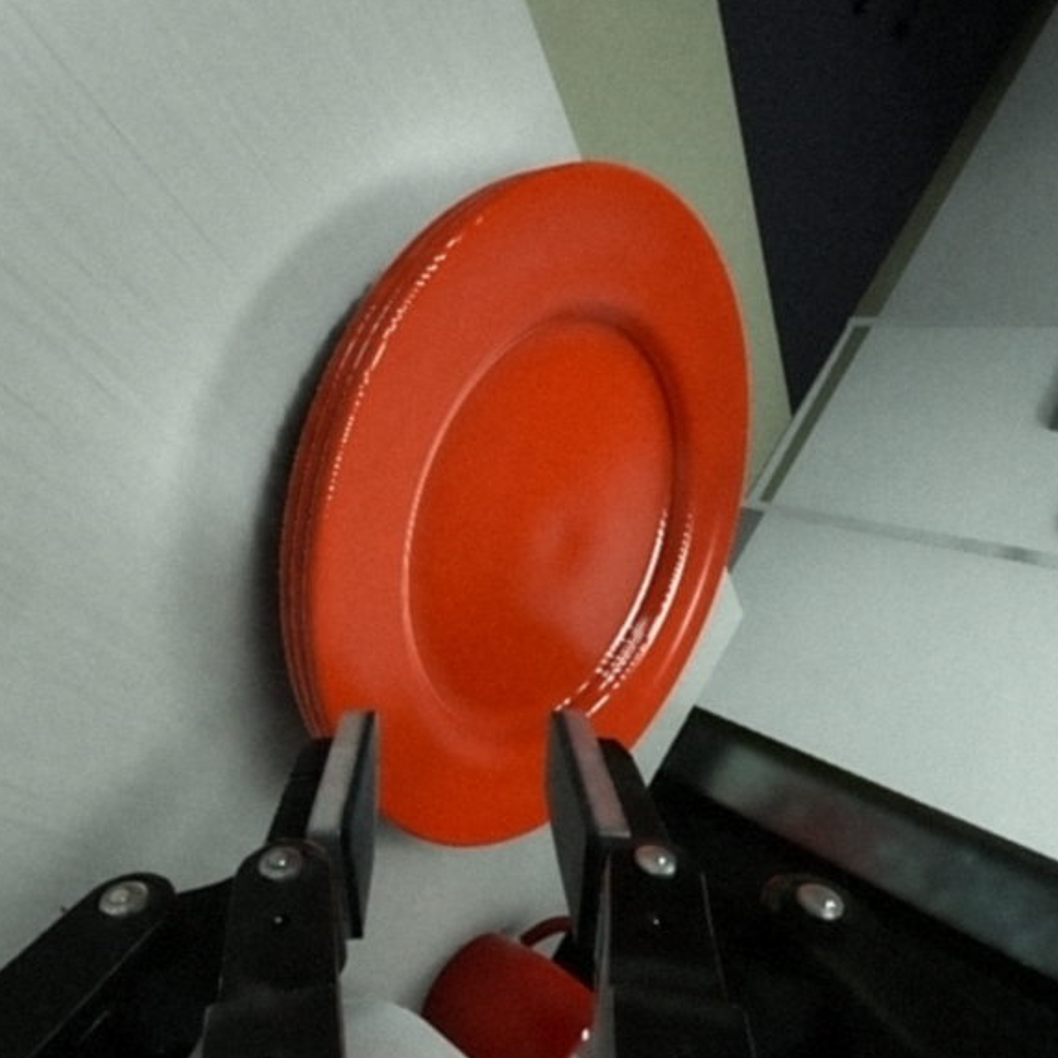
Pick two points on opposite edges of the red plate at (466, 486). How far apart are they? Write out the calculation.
Physical span ≈ 24.2 cm
Edge pixels: (415, 836), (637, 170)
Apparent span = sqrt((637 - 415)^2 + (836 - 170)^2) = 702 px
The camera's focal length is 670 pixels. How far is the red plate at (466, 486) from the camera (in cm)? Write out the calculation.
Depth = focal length * physical span / apparent span = 670 * 24.2 / 702 = 23.1 cm
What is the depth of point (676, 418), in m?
0.306
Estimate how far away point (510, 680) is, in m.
0.284
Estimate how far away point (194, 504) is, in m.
0.187
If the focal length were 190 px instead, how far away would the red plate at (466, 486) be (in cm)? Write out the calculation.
Depth = focal length * physical span / apparent span = 190 * 24.2 / 702 = 6.5 cm
